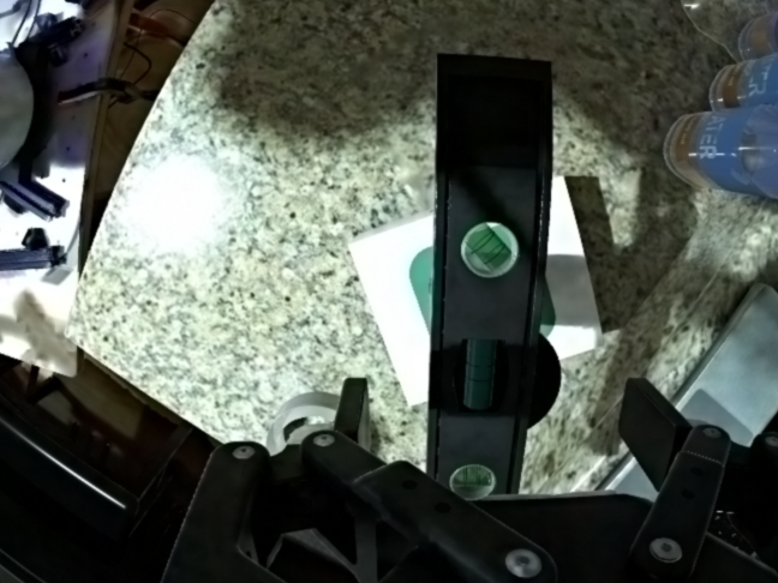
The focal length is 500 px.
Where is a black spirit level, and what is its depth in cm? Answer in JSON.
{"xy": [486, 186], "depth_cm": 15.3}
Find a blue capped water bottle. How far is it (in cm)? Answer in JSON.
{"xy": [758, 150], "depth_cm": 24.1}
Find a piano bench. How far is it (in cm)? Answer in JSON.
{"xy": [36, 479], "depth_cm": 102.0}
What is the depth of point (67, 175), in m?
0.491
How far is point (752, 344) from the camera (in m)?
0.296
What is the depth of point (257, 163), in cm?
39.0
